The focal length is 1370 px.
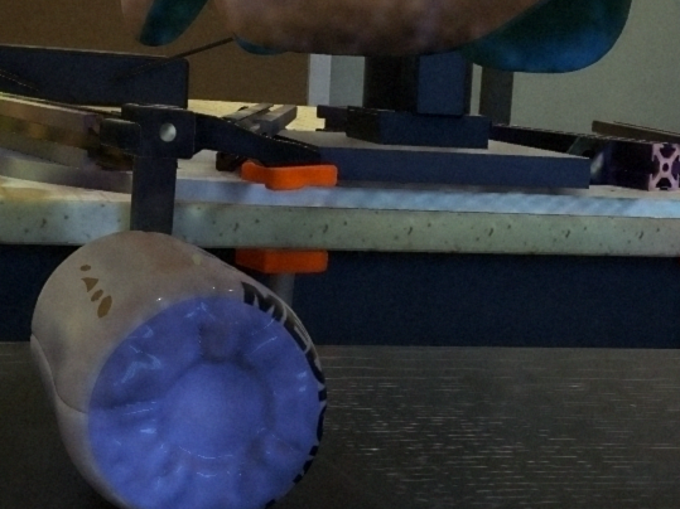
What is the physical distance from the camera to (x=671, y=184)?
2.439ft

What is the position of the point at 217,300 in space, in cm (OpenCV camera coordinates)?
(-2.3, 0.9, 25.8)

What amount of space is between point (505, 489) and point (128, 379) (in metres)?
0.10

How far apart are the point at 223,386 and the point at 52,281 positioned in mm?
69

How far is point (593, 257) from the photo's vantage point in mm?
738

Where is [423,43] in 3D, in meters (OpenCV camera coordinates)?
(0.008, -0.020, 0.129)

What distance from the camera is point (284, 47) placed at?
133 millimetres

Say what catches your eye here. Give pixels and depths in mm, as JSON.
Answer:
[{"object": "cylinder", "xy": [164, 420], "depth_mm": 260}]

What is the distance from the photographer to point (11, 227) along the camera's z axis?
59.5cm

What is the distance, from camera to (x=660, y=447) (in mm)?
345

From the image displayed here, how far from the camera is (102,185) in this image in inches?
25.26

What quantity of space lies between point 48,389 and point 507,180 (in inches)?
16.32

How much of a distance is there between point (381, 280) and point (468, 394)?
1.017 ft

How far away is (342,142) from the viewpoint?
0.69m

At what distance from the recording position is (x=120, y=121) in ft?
1.92
